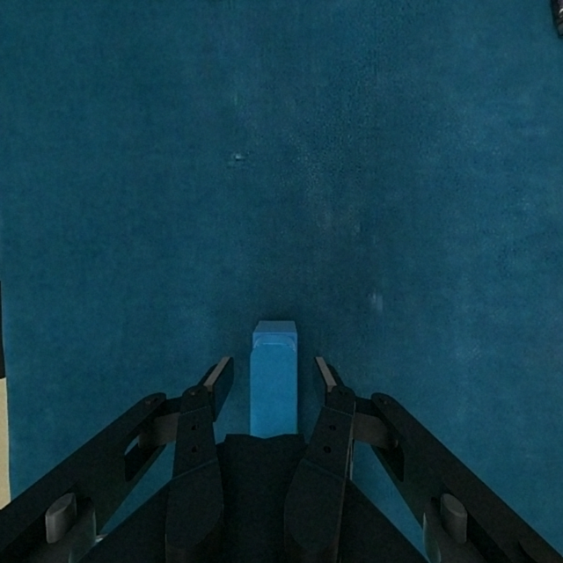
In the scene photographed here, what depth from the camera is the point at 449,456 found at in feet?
0.193

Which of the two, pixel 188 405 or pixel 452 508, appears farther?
pixel 188 405

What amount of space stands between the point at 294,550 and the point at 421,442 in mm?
57

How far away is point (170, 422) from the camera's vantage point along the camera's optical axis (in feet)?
0.273

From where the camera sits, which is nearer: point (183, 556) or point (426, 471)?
point (183, 556)

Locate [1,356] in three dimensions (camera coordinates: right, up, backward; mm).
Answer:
(-343, -92, -212)

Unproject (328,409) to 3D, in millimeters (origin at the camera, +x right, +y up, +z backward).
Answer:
(20, -54, -73)

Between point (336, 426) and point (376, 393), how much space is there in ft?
0.125

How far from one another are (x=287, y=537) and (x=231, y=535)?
15 millimetres

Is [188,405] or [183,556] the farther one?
[188,405]

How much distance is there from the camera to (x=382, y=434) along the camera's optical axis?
3.18 inches

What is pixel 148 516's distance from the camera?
45 millimetres

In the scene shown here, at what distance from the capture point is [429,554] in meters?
0.047

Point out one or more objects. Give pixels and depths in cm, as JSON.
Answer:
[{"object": "blue block", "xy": [273, 336], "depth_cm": 11.7}]

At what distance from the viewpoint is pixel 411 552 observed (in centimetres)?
3.9

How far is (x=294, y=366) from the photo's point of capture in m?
0.104

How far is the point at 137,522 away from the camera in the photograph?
44 millimetres

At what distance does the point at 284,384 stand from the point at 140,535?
0.072m
